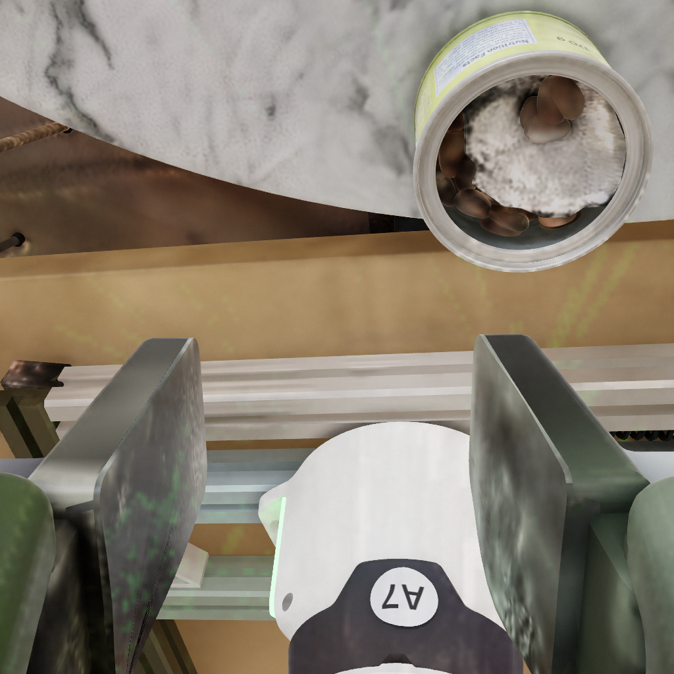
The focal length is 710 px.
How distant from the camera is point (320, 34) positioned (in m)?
0.296

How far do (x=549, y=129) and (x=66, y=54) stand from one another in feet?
0.682

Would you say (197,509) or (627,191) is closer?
(197,509)

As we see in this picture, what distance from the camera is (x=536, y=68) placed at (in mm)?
240

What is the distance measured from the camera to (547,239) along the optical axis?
297mm

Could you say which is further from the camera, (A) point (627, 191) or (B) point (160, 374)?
(A) point (627, 191)

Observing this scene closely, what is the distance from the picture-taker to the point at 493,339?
0.084m

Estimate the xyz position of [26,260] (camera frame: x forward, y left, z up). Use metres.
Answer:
(0.437, 0.192, 0.047)

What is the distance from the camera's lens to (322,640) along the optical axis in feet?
1.078

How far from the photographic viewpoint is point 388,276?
39.9 cm

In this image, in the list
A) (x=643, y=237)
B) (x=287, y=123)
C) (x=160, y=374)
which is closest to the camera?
(x=160, y=374)

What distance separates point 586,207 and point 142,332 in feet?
0.901

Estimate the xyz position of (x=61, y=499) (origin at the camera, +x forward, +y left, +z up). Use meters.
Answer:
(0.053, 0.021, -0.012)

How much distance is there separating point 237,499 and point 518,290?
0.737 ft

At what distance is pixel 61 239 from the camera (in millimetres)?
1246

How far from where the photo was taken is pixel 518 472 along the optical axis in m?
0.068

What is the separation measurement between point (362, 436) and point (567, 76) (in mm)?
230
